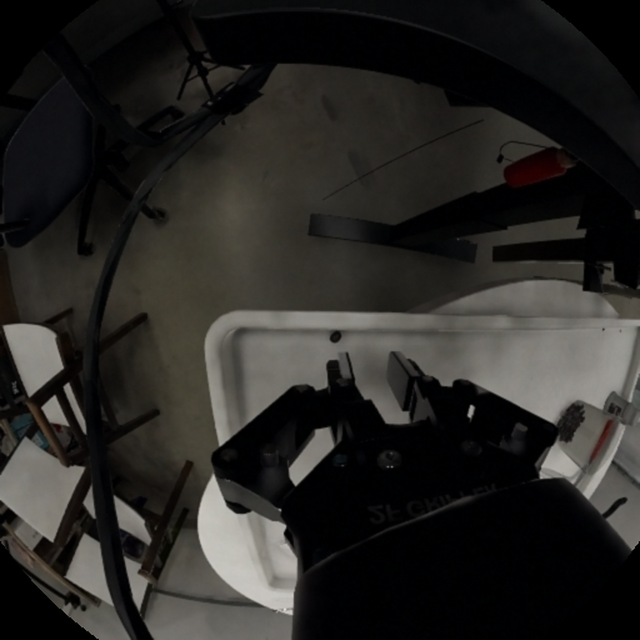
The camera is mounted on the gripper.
Is the surface at (400, 320) on the left or right of the gripper as seen in the photo?
right
What is the fingertip distance to the surface at (369, 338) (cm)? Round it.
5
Could you tell me the side and height adjustment to line the gripper up with the surface at (504, 310) (cm)? Round it.
right 15 / up 2
In the approach direction, what's the distance between the fingertips and the surface at (504, 310) (cm)? Round it.
6
